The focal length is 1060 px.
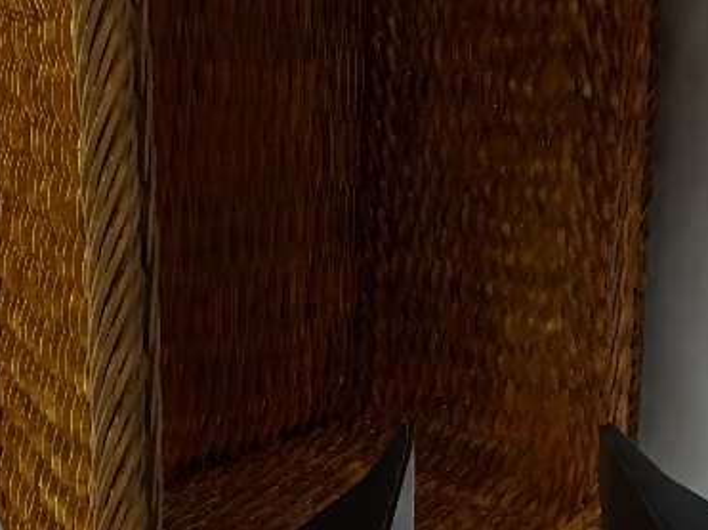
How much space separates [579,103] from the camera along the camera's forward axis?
1.105ft

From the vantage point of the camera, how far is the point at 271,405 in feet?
1.170

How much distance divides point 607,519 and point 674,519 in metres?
0.035

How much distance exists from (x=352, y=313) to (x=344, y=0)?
0.357 feet

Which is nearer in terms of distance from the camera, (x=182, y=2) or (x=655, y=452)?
(x=182, y=2)

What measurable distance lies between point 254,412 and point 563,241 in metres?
0.116

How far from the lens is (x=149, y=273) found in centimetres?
21.7

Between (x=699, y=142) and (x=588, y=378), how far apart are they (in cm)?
9.0

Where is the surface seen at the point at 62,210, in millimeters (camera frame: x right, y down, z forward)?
(-64, -12, 241)

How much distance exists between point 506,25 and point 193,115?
10.8 centimetres

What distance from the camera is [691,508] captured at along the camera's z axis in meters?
0.158

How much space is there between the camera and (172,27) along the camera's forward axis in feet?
1.005

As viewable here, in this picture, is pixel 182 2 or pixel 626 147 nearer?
pixel 182 2

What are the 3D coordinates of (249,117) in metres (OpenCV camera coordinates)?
(-0.032, -0.045, 0.329)

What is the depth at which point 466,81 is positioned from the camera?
0.357m

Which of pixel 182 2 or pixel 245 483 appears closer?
pixel 182 2

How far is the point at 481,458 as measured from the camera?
14.55 inches

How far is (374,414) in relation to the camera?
38.5 cm

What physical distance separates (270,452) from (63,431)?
11.7cm

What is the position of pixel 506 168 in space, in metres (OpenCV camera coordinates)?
(0.051, -0.032, 0.353)

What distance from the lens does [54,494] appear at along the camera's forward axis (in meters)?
0.261
